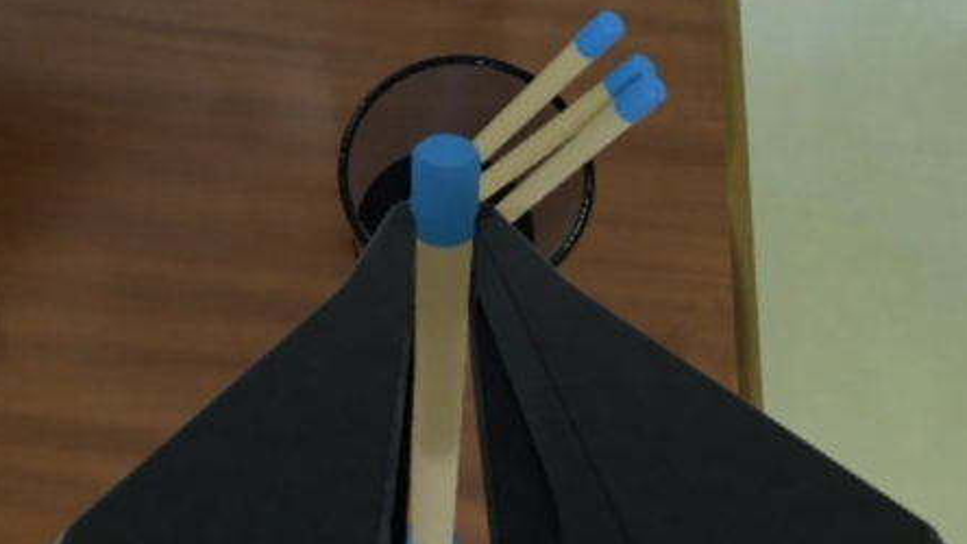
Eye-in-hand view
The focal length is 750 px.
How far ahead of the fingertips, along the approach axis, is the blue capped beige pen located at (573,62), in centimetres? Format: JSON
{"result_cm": 12.8}
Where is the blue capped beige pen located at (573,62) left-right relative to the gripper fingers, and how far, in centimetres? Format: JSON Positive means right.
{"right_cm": 4.9}
